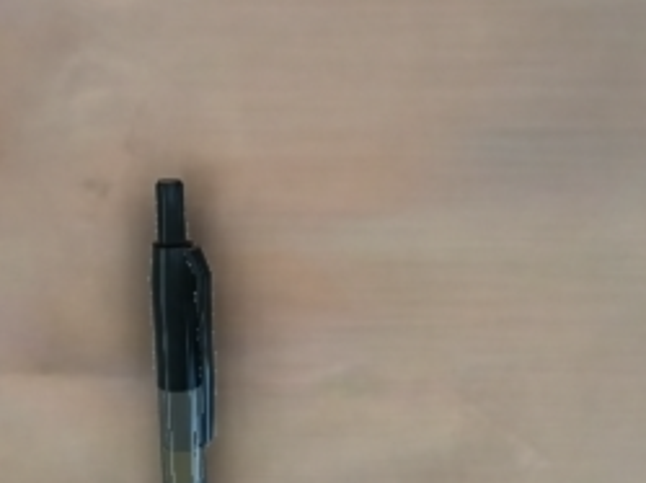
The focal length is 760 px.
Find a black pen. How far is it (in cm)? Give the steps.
Location: (177, 383)
Opposite edges: (157, 400), (213, 400)
Size in the image = 213 − 157 = 56 px
Physical size ≈ 1.2 cm
Depth = focal length × physical size / size in the image = 760 × 1.2 / 56 = 16.3 cm
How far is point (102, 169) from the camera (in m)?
0.153
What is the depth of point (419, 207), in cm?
15.7
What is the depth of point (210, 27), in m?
0.147
